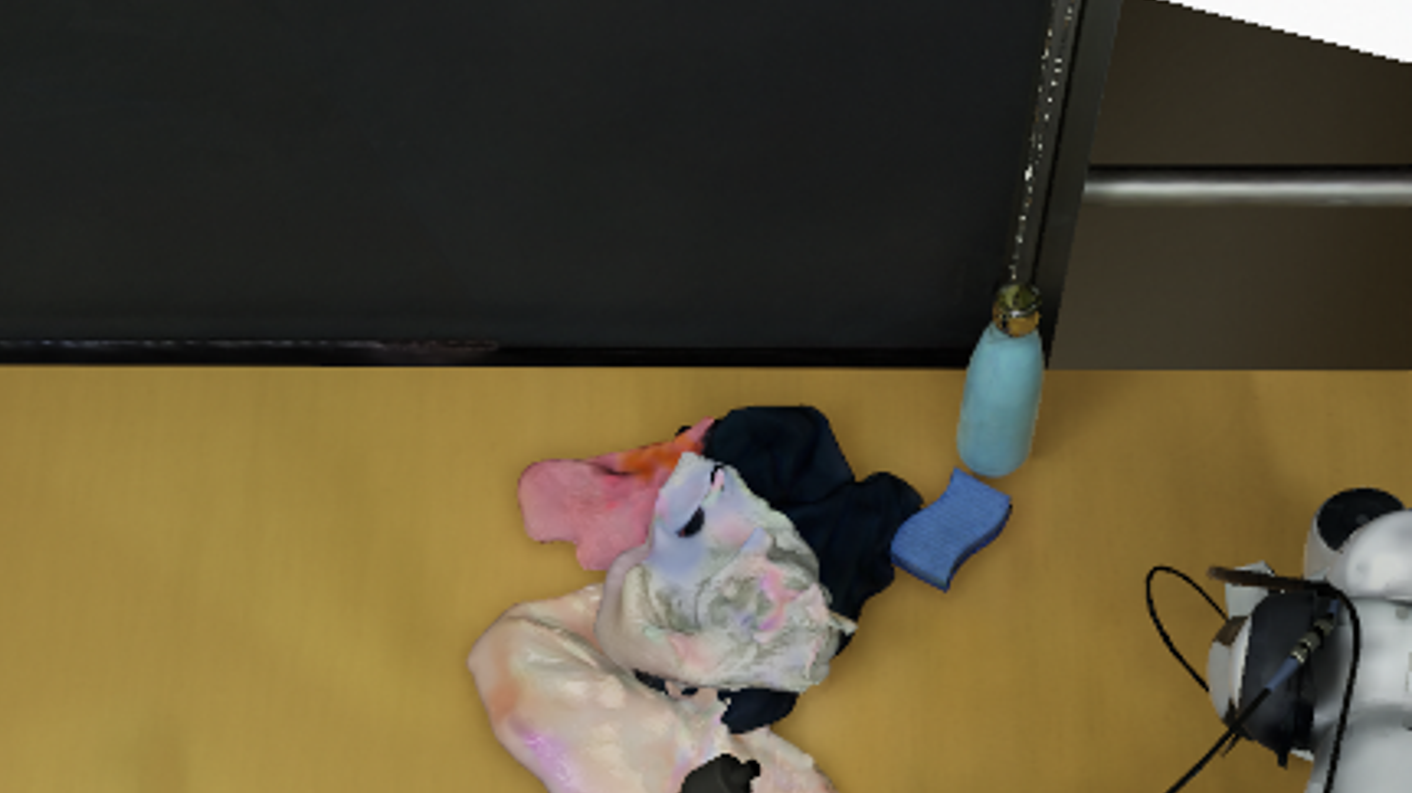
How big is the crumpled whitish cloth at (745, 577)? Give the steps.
True size ≈ 18.1 cm
Edge pixels: (675, 687), (785, 515)
Size in pixels = sqrt((785 - 675)^2 + (687 - 515)^2) = 204 px
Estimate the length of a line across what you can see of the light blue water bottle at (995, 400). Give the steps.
True size ≈ 6.8 cm
Edge pixels: (963, 394), (1038, 409)
Size in pixels = sqrt((1038 - 963)^2 + (409 - 394)^2) = 76 px
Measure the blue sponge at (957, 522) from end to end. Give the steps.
True size ≈ 11.3 cm
Edge pixels: (910, 573), (990, 488)
Size in pixels = sqrt((990 - 910)^2 + (573 - 488)^2) = 117 px
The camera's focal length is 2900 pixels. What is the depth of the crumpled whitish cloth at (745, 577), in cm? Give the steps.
Depth = focal length * true size / size in pixels = 2900 * 18.1 / 204 = 257.3 cm
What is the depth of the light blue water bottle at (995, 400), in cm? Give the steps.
Depth = focal length * true size / size in pixels = 2900 * 6.8 / 76 = 259.5 cm
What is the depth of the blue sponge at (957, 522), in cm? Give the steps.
Depth = focal length * true size / size in pixels = 2900 * 11.3 / 117 = 280.1 cm
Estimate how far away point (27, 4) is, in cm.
236.2
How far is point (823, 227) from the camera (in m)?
2.624
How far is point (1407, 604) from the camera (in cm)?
187.5
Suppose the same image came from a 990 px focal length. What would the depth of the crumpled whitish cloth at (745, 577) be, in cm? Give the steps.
Depth = focal length * true size / size in pixels = 990 * 18.1 / 204 = 87.8 cm
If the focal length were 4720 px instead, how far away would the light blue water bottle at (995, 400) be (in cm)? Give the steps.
Depth = focal length * true size / size in pixels = 4720 * 6.8 / 76 = 422.3 cm
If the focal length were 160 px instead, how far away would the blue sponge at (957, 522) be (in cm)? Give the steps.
Depth = focal length * true size / size in pixels = 160 * 11.3 / 117 = 15.5 cm
